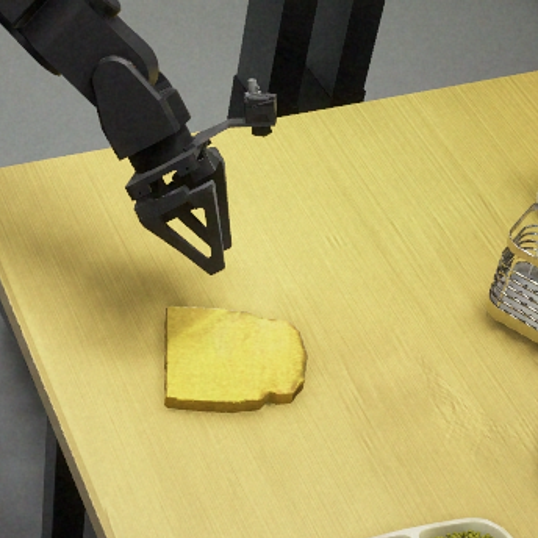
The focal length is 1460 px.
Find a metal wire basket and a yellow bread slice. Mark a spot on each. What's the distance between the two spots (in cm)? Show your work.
Metal wire basket: pixel (529, 302), depth ≈ 137.2 cm
Yellow bread slice: pixel (279, 360), depth ≈ 129.3 cm
Offset across the image ≈ 24.6 cm
Depth offset = 137.2 - 129.3 = 7.9 cm
Straight-line distance = sqrt(offset across the image^2 + depth offset^2) = sqrt(24.6^2 + 7.9^2) = 25.8 cm
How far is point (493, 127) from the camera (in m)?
1.56
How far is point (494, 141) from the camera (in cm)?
154.7
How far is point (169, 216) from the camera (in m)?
1.21
